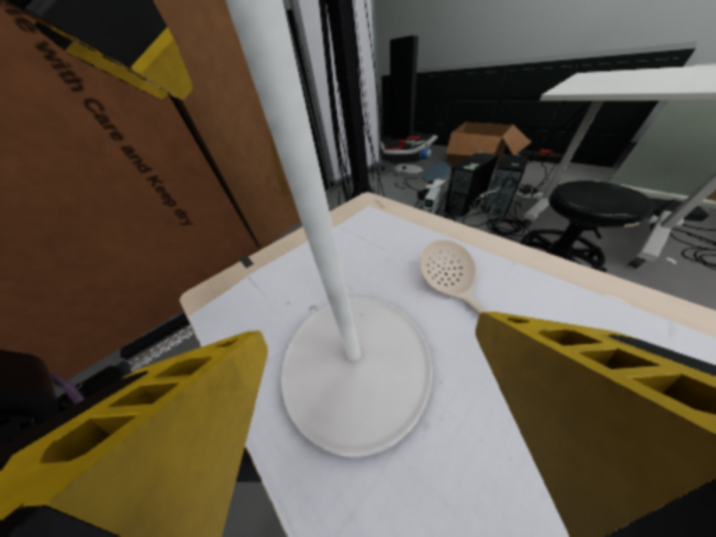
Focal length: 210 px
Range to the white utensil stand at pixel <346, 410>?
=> 10.0 in
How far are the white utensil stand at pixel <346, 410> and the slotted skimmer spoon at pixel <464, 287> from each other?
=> 10.8 in
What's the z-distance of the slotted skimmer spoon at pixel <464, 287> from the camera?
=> 14.7 in
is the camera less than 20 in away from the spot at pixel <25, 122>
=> Nope
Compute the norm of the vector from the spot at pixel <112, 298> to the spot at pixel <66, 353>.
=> 13.1 in
